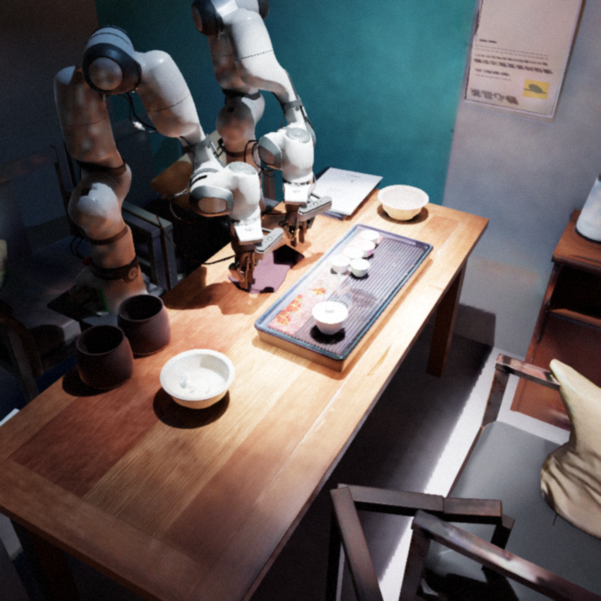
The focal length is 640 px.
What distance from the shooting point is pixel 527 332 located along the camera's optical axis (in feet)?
8.43

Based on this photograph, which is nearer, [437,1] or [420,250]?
[420,250]

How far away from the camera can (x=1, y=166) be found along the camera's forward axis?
2178mm

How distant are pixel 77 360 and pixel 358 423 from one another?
2.184 ft

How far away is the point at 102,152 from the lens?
1.49 meters

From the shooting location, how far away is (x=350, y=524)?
4.200 feet

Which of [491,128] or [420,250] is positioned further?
[491,128]

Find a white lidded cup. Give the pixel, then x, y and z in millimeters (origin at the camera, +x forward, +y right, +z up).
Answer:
(332, 327), at (1580, 80, -66)

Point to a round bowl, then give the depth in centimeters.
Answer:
[194, 385], 152.2 centimeters

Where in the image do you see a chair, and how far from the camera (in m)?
(443, 508), 1.320 m

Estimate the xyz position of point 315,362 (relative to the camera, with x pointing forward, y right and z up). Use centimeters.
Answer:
(159.9, 3.8, -15.5)

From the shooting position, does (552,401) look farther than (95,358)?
Yes

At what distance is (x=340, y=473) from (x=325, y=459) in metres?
0.84

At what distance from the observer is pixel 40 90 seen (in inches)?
107.25

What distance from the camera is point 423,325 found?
175.9 centimetres

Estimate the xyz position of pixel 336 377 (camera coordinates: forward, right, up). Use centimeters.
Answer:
(156.2, 8.9, -18.8)

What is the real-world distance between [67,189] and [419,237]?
1.31m

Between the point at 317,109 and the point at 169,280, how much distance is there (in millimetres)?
891

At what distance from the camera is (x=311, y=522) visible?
2015mm

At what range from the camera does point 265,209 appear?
7.260 ft

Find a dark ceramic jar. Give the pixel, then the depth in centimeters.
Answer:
(99, 342), 158.2 centimeters
